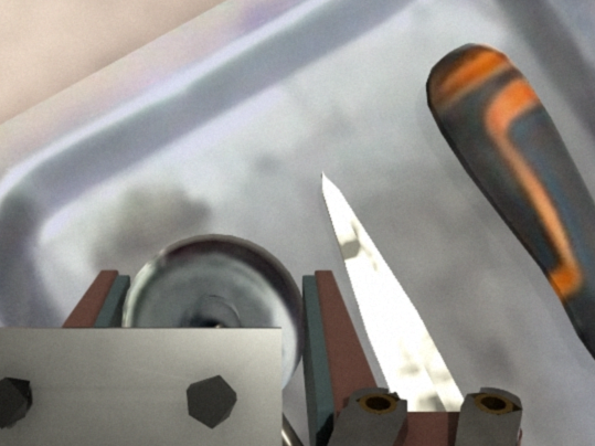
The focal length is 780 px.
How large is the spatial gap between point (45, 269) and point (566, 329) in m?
0.155

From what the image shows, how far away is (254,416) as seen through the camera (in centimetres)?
6.1

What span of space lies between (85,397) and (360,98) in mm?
194

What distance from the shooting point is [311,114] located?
24.3 cm

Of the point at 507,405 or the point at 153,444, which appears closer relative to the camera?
the point at 153,444

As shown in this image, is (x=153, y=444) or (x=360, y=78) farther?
(x=360, y=78)

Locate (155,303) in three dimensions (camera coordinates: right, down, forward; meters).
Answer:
(-0.032, 0.018, 0.174)

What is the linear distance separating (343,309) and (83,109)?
0.336ft

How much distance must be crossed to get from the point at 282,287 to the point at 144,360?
0.379 ft

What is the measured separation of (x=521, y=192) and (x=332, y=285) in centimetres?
6.7

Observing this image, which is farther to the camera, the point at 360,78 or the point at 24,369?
the point at 360,78

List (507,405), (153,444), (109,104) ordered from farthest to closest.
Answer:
(109,104), (507,405), (153,444)

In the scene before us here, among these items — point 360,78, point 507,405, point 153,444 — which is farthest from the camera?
point 360,78

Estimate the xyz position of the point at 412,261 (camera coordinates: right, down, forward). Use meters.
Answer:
(0.034, 0.011, 0.235)

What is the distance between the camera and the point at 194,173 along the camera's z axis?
0.780ft

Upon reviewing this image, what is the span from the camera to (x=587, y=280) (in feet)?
0.702

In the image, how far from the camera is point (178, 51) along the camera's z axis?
8.92 inches

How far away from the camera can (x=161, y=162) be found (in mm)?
238

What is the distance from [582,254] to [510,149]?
0.034 m

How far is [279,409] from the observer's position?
6.1 centimetres

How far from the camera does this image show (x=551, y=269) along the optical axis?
0.220m

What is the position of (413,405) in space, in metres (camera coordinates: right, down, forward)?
(0.032, 0.050, 0.216)

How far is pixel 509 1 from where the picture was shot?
25.2 cm
